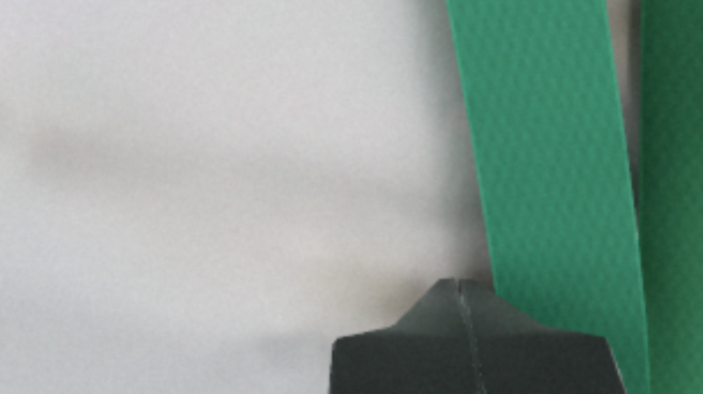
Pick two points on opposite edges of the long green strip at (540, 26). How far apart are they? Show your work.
Real size ≈ 1.6 cm
Opposite edges: (451, 38), (608, 17)
Apparent size = sqrt((608 - 451)^2 + (38 - 17)^2) = 158 px
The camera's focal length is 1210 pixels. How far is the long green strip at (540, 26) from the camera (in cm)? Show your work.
Distance from the camera = focal length * real size / apparent size = 1210 * 1.6 / 158 = 12.3 cm
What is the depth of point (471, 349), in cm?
10.7
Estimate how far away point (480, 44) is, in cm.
12.6
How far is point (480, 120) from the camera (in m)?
0.128
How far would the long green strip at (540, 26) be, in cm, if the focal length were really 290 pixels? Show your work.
Distance from the camera = focal length * real size / apparent size = 290 * 1.6 / 158 = 2.9 cm
